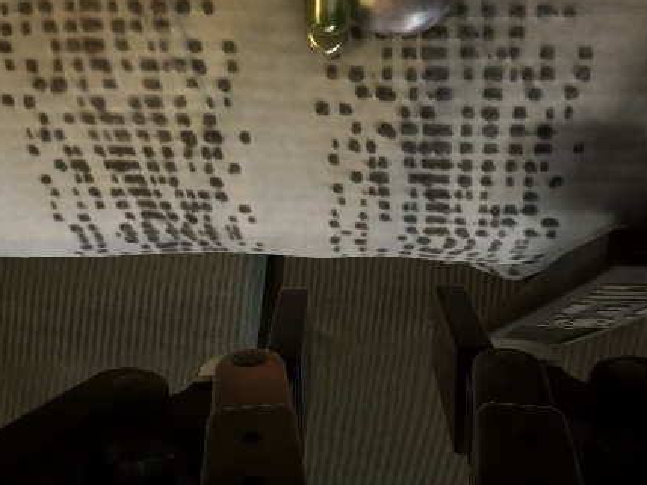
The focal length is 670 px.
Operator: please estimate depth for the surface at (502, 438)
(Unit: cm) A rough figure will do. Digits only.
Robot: 8
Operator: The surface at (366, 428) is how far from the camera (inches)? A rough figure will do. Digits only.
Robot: 18
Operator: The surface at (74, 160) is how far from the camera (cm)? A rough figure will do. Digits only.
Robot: 27
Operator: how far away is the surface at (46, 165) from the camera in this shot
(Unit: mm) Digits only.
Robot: 270
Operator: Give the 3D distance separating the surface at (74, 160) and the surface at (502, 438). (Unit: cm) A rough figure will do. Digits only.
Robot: 23
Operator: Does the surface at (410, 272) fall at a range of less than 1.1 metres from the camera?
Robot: Yes
